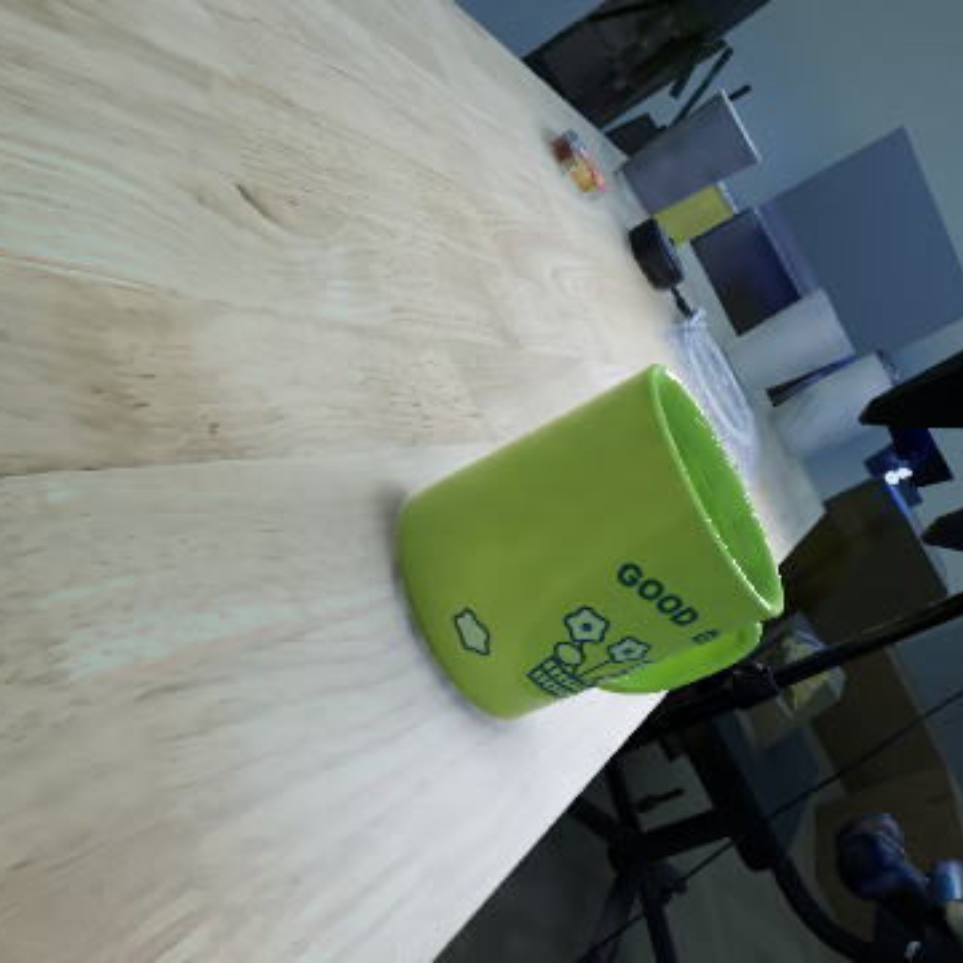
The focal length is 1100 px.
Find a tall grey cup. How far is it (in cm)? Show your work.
Location: (710, 137)
Endpoints: (620, 190), (741, 126)
Size in pixels = sqrt((741 - 620)**2 + (190 - 126)**2) = 137 px
Physical size ~ 13.5 cm
Depth = focal length * physical size / size in pixels = 1100 * 13.5 / 137 = 108.4 cm
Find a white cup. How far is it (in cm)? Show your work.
Location: (793, 346)
Endpoints: (773, 318), (802, 376)
Size in pixels = sqrt((802 - 773)**2 + (376 - 318)**2) = 65 px
Physical size ~ 7.6 cm
Depth = focal length * physical size / size in pixels = 1100 * 7.6 / 65 = 128.6 cm
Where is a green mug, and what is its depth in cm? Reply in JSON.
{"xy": [547, 563], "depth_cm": 31.8}
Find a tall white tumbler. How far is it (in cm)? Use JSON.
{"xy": [811, 432], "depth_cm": 137.0}
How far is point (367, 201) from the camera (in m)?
0.479
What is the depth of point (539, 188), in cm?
81.1
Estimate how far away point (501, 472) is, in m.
0.337
